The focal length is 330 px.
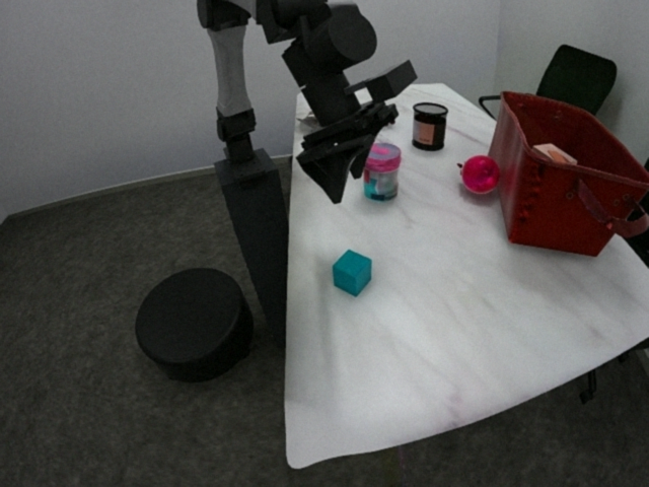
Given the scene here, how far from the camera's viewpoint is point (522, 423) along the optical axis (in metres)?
0.856

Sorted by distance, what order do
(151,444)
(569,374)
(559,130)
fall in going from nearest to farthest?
1. (569,374)
2. (559,130)
3. (151,444)

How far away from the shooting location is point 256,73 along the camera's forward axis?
1848mm

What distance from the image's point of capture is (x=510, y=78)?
1.715m

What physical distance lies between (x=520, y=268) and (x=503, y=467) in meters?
0.782

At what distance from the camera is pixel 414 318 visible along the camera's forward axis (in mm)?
415

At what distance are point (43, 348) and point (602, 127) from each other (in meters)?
2.308

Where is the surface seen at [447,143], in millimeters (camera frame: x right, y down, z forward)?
(324, -262, 791)

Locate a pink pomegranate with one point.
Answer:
(480, 174)

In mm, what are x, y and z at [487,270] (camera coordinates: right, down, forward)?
(252, 42, 463)

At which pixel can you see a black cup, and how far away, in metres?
(436, 116), 0.698 metres

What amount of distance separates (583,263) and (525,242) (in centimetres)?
12.3

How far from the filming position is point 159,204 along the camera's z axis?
2053 mm

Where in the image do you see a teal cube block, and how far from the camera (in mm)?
(344, 269), 435 mm

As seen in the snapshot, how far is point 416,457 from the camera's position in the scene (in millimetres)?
845

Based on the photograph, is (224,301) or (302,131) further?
(224,301)

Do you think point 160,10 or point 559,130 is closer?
point 559,130

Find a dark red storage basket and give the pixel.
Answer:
(559, 206)

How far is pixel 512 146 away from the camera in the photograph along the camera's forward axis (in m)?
0.508

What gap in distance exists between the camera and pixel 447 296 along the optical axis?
43.5cm

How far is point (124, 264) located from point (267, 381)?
1.142m
